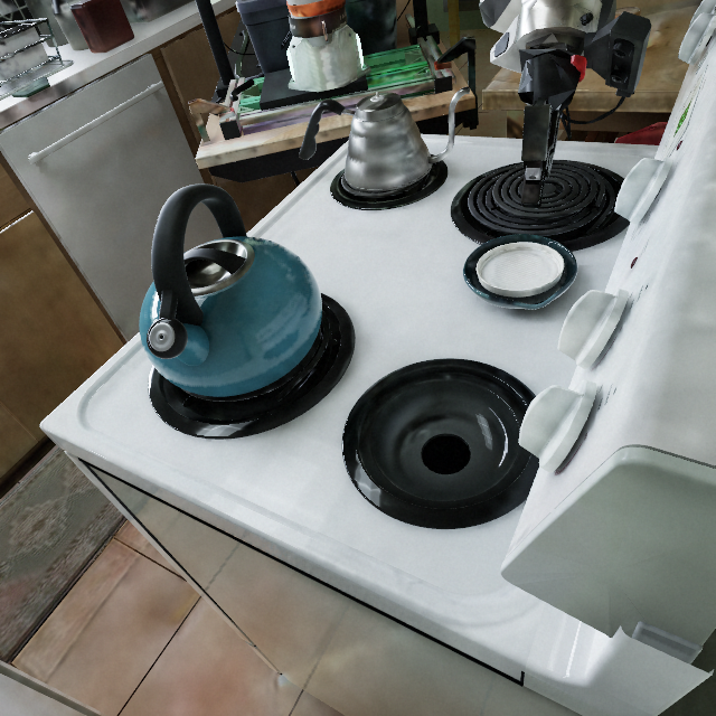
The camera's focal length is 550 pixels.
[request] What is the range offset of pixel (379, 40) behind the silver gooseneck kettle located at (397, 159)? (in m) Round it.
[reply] about 0.50 meters
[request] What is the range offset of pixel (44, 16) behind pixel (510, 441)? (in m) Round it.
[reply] about 1.33 meters
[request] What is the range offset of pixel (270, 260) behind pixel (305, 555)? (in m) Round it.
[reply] about 0.11 meters
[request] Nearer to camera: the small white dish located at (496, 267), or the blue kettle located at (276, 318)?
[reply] the blue kettle
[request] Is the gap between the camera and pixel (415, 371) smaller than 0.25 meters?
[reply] no
